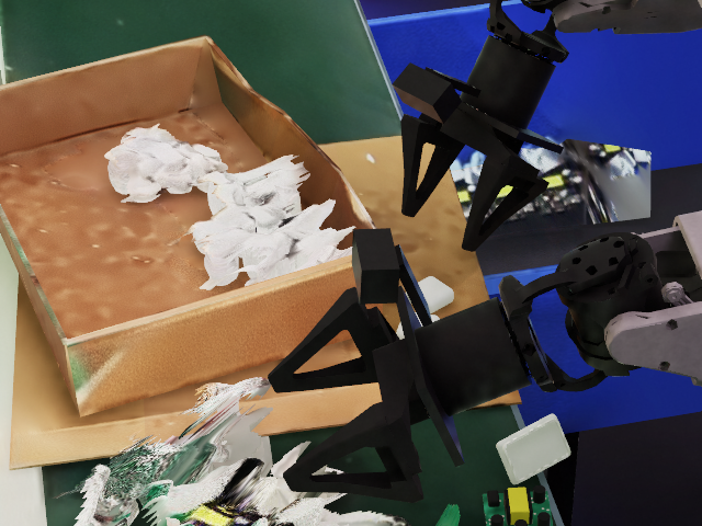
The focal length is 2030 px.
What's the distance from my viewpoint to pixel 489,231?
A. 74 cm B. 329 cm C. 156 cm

C.

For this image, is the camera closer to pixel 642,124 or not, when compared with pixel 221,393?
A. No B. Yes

A.

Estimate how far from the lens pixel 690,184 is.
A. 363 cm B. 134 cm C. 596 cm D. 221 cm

D.

